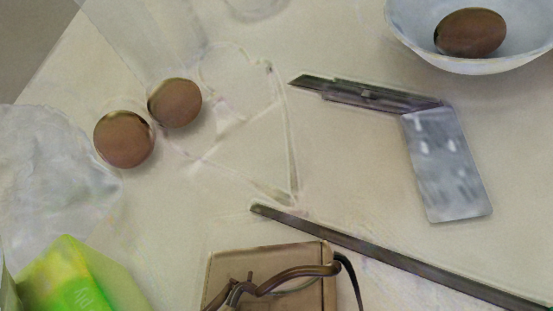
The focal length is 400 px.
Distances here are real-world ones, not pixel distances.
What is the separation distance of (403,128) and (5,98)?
63.99 inches

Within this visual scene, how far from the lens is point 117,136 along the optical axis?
0.407 m

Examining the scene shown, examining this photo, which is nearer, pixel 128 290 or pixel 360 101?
pixel 128 290

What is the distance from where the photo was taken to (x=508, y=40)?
0.378 metres

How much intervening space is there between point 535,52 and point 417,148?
0.112 metres

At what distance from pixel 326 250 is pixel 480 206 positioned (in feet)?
0.401

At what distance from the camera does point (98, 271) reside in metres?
0.295

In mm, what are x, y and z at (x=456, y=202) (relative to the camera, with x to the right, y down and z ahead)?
(138, 36, 305)

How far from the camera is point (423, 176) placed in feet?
1.066

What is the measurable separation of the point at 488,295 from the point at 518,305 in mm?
18

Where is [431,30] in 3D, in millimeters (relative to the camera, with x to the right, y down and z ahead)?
(161, -130, 414)

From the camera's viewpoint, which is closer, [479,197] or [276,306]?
[276,306]

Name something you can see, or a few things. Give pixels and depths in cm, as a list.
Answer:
- brown ovoid (166,104): 41.5 cm
- utility knife (383,96): 38.8 cm
- dark framed glasses (308,273): 23.5 cm
- long thin strip (384,253): 30.2 cm

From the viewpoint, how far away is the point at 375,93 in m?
0.388

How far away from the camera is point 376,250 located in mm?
305

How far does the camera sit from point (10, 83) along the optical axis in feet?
5.094

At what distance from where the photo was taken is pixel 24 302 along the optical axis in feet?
0.901

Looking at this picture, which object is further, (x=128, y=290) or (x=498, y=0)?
(x=498, y=0)
